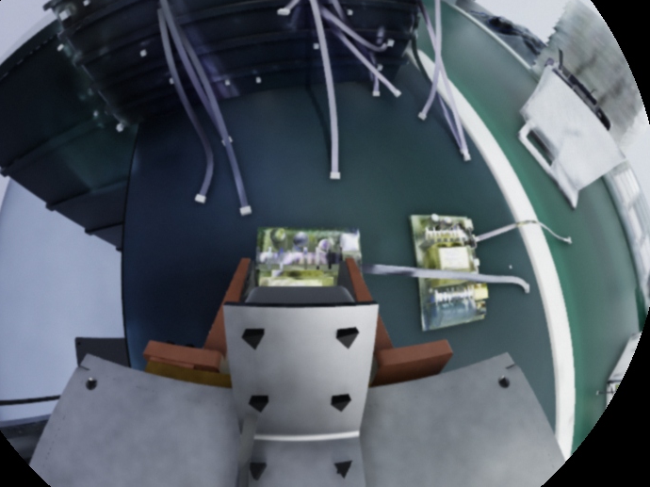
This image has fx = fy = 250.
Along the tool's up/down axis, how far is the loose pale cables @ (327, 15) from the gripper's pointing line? It's 18 centimetres up.
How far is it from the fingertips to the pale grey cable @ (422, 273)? The pale grey cable @ (422, 273) is 9 centimetres away.
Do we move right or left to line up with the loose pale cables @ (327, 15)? Right, judging by the image.
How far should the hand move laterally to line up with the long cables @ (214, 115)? Estimate: 8 centimetres to the left.
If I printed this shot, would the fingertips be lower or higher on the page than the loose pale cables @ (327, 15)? In the shot, the fingertips appear lower than the loose pale cables @ (327, 15).
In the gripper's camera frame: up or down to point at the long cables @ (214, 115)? I'd say up.
